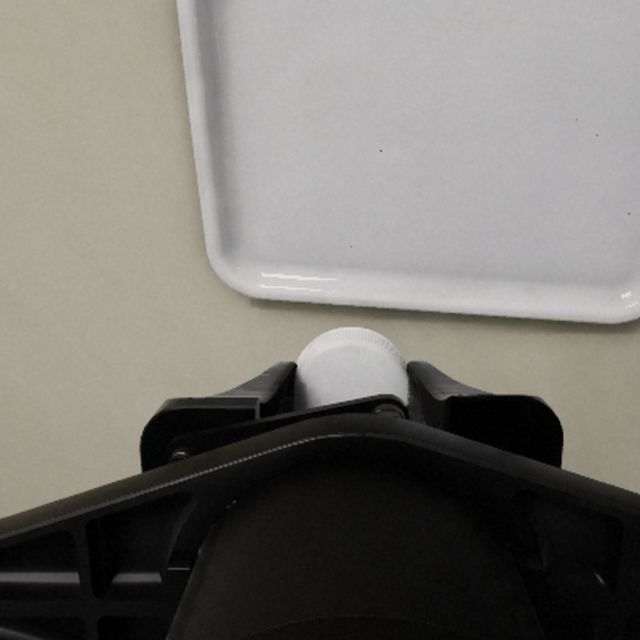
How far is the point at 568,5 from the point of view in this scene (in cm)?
21.8

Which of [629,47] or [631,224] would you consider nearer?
[629,47]

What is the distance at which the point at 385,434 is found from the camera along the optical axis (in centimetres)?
8.7

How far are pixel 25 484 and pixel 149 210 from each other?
0.958ft

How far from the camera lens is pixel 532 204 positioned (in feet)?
0.883

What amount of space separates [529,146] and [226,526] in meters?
0.239

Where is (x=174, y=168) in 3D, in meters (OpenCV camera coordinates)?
(-0.082, -0.087, 0.296)

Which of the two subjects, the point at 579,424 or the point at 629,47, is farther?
the point at 579,424

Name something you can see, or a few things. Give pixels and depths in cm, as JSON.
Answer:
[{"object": "white tray", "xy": [584, 130], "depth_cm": 24.5}]

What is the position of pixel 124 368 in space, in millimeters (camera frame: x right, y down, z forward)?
(-136, 32, 383)

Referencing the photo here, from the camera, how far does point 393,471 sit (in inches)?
3.36

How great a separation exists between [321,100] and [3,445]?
0.378 metres

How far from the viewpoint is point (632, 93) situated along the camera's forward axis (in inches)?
9.15

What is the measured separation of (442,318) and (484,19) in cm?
16.6

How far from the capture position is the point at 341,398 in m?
0.173

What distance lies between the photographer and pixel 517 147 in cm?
25.5

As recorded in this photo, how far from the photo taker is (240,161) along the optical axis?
0.933ft

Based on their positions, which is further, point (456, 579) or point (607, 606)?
point (607, 606)
